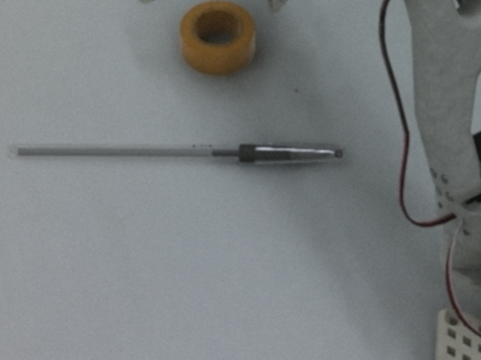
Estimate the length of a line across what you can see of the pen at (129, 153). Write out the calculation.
Actual size ≈ 13.4 cm
Opposite edges: (6, 153), (255, 153)
Apparent size = 255 - 6 = 249 px
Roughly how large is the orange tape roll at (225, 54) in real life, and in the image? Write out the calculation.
Actual size ≈ 4.1 cm
Opposite edges: (180, 37), (254, 37)
Apparent size = 254 - 180 = 74 px
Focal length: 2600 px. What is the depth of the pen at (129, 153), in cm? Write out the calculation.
Distance = focal length × actual size / apparent size = 2600 × 13.4 / 249 = 139.9 cm
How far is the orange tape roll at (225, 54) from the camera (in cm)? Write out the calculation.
Distance = focal length × actual size / apparent size = 2600 × 4.1 / 74 = 144.1 cm
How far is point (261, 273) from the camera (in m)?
1.355
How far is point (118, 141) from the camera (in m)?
1.411
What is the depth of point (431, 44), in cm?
120.0
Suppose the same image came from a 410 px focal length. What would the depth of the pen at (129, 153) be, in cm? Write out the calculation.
Distance = focal length × actual size / apparent size = 410 × 13.4 / 249 = 22.1 cm
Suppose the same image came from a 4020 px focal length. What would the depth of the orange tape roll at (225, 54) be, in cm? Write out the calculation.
Distance = focal length × actual size / apparent size = 4020 × 4.1 / 74 = 222.7 cm
